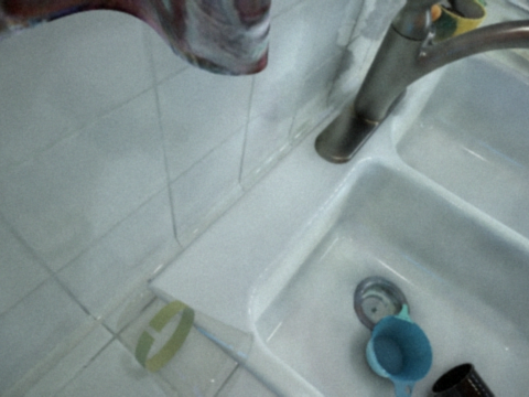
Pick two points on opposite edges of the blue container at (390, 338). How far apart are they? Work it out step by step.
Real span ~ 9.7 cm
Opposite edges: (374, 371), (427, 337)
Span in the image = sqrt((427 - 374)**2 + (371 - 337)**2) = 63 px
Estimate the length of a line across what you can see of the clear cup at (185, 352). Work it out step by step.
Real span ~ 12.6 cm
Opposite edges: (118, 321), (238, 377)
Span in the image = sqrt((238 - 118)**2 + (377 - 321)**2) = 132 px
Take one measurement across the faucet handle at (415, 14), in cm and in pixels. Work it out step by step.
Real span ~ 4.2 cm
Opposite edges: (401, 8), (431, 21)
Span in the image = sqrt((431 - 401)**2 + (21 - 8)**2) = 33 px
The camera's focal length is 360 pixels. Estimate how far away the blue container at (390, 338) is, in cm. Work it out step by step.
Distance from the camera = focal length * real span / span in the image = 360 * 9.7 / 63 = 55.4 cm
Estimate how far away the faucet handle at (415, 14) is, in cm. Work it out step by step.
Distance from the camera = focal length * real span / span in the image = 360 * 4.2 / 33 = 45.8 cm
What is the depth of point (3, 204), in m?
0.192
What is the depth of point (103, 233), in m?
0.284
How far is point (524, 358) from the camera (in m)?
0.615
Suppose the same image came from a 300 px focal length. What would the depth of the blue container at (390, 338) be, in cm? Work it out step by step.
Distance from the camera = focal length * real span / span in the image = 300 * 9.7 / 63 = 46.2 cm
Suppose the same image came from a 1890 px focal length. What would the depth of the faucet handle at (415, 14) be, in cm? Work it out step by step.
Distance from the camera = focal length * real span / span in the image = 1890 * 4.2 / 33 = 240.5 cm
